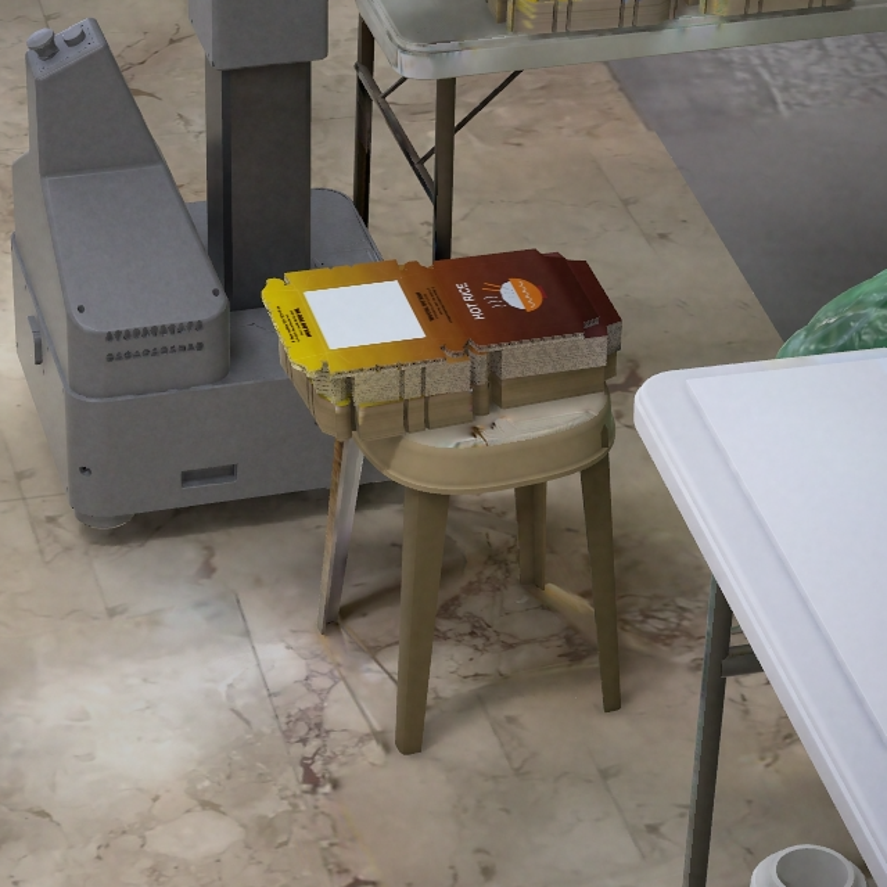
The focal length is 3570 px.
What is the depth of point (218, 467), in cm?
482.8
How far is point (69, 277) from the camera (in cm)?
468.1
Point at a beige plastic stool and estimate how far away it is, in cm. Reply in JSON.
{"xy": [531, 442], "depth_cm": 429.1}
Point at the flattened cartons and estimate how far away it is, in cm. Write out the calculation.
Position in the image: (351, 327)
Edge pixels: (277, 326), (581, 288)
Span in the image = √((581 − 277)² + (326 − 288)²) = 306 px
Real span ≈ 38.2 cm
Depth = focal length × real span ÷ span in the image = 3570 × 38.2 ÷ 306 = 445.7 cm
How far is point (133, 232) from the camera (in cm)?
472.5
